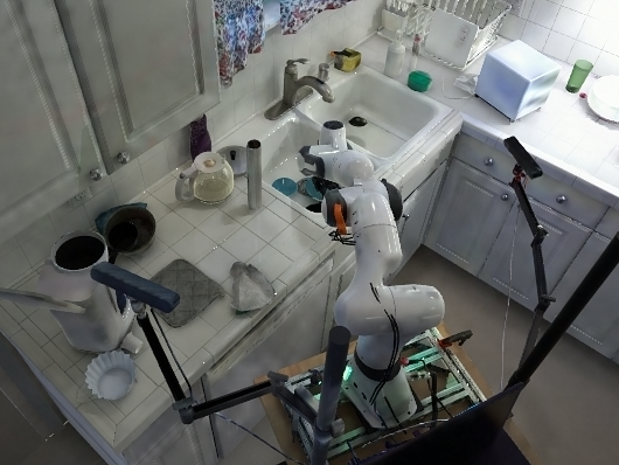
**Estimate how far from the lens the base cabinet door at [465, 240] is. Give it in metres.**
2.74 meters.

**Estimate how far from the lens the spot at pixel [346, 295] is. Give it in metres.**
1.32 meters.

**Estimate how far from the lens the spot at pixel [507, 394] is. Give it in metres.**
1.12 meters.

